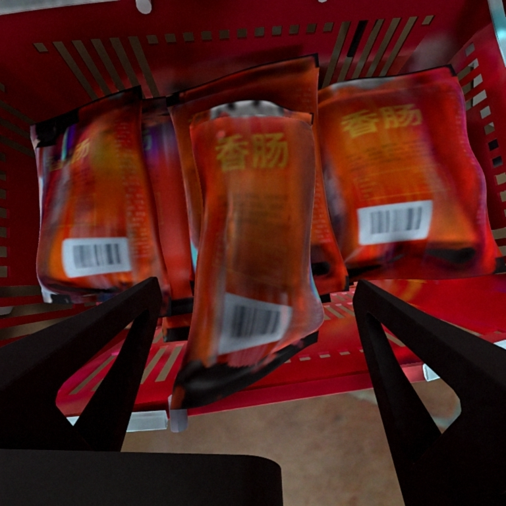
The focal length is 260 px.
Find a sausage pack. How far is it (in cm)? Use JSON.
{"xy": [238, 257], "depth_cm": 12.1}
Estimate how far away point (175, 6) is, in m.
0.17
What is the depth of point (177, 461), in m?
0.04
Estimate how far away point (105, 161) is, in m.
0.15
